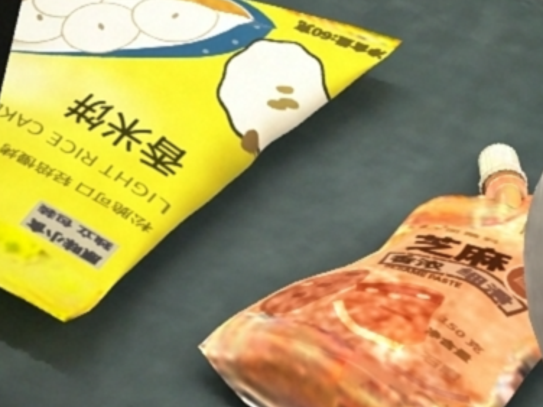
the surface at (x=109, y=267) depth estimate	104.6 cm
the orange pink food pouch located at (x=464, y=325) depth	101.2 cm
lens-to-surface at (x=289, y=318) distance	100.9 cm
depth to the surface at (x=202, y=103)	111.1 cm
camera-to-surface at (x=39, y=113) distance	109.7 cm
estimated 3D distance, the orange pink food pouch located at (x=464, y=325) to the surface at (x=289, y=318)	6.5 cm
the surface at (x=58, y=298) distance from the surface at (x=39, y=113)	9.8 cm
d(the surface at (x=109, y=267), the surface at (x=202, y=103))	9.8 cm
